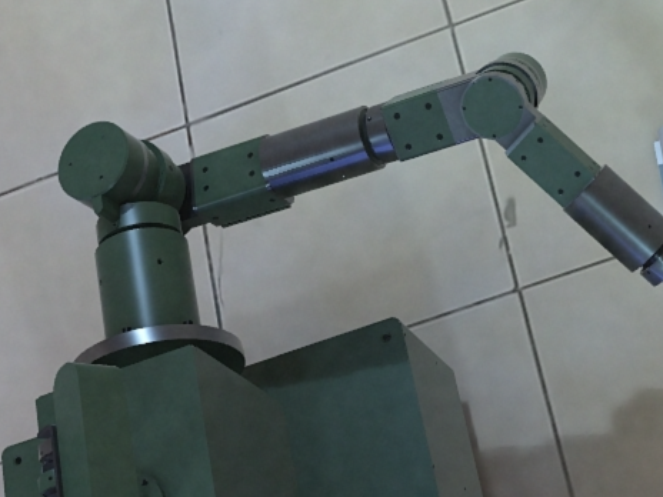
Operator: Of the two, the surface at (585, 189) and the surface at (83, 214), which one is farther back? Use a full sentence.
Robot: Of the surface at (585, 189) and the surface at (83, 214), the more remote from the camera is the surface at (83, 214).
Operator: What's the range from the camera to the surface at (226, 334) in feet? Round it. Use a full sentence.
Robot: The distance from the camera to the surface at (226, 334) comes out to 5 ft.
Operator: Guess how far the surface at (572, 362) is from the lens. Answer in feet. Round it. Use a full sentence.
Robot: The z-distance from the camera to the surface at (572, 362) is 6 ft.
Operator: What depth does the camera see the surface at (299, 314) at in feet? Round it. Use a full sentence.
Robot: In this image, the depth of the surface at (299, 314) is roughly 7 ft.
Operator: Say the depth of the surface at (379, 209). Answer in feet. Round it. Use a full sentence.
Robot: From the viewpoint of this photo, the surface at (379, 209) is 7 ft away.
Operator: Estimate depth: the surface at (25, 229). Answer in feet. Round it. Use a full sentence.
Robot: In camera coordinates, the surface at (25, 229) has a depth of 8 ft.
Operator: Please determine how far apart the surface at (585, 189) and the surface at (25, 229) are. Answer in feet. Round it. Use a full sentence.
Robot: The vector from the surface at (585, 189) to the surface at (25, 229) has a length of 4 ft.
